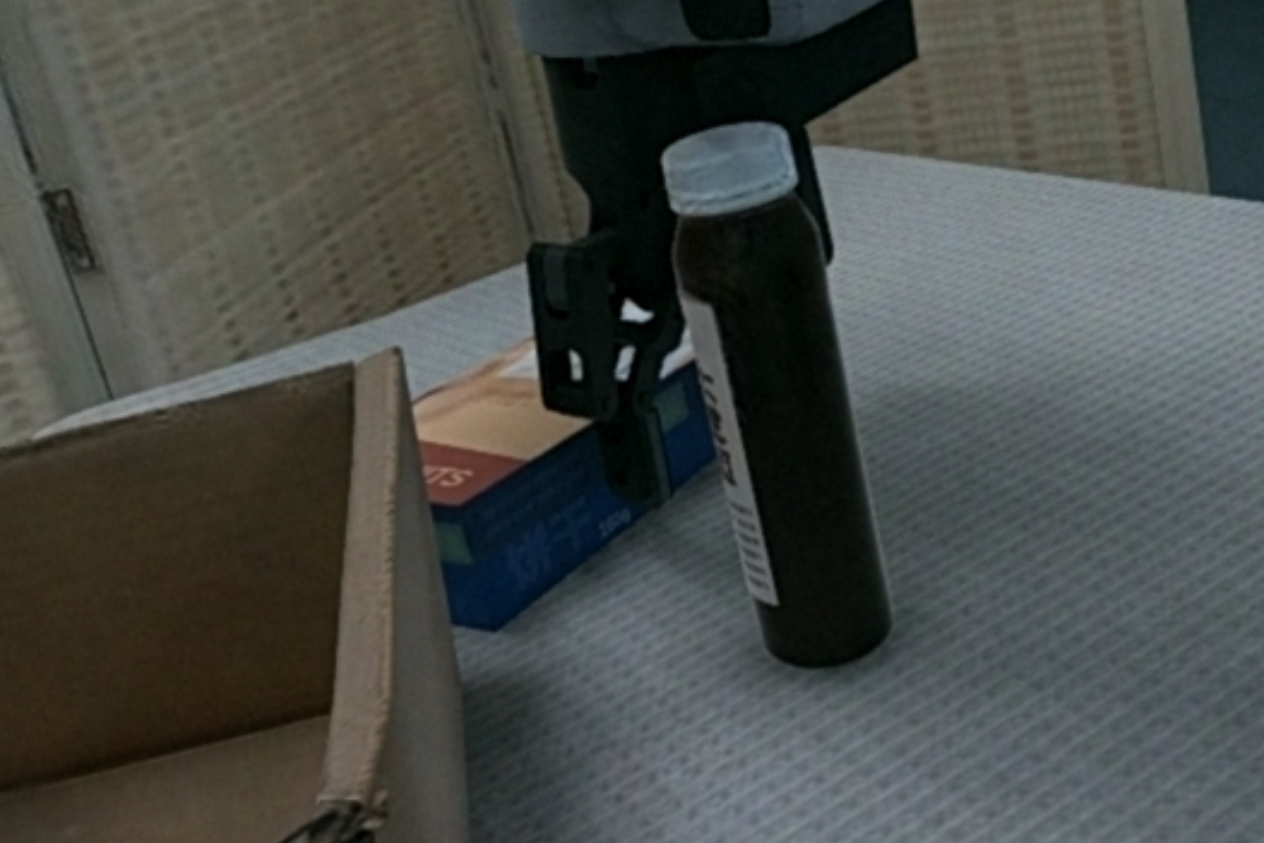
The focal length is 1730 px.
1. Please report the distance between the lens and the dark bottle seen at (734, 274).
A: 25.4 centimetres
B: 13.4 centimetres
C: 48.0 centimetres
C: 48.0 centimetres
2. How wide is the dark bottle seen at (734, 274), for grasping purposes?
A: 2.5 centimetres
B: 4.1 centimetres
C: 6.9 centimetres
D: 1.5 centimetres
B: 4.1 centimetres
